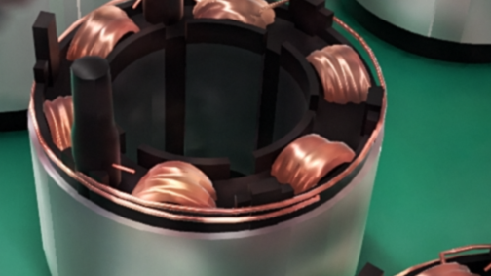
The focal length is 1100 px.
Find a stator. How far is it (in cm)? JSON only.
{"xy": [182, 151], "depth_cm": 17.9}
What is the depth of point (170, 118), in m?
0.17
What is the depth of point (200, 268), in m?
0.14
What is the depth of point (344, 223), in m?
0.15
